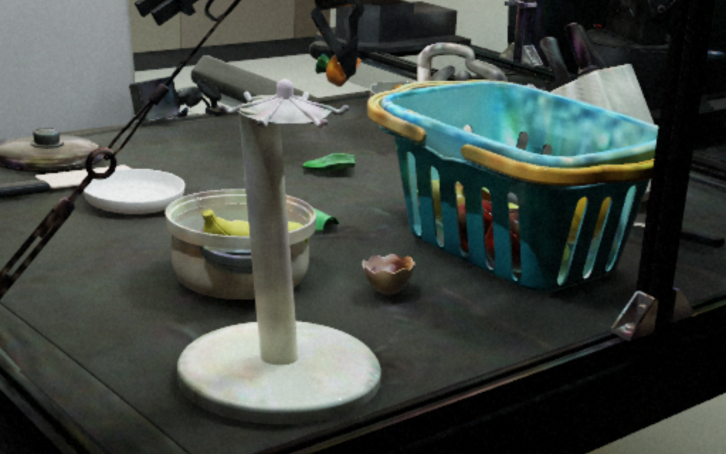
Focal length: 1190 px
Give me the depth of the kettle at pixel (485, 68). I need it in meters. 1.316 m.
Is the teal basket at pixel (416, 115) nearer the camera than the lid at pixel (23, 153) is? Yes.
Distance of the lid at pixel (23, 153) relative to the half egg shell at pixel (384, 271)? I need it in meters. 0.486 m.
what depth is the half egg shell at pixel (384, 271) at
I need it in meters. 0.953 m.
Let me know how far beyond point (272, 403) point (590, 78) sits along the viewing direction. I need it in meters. 0.440 m.
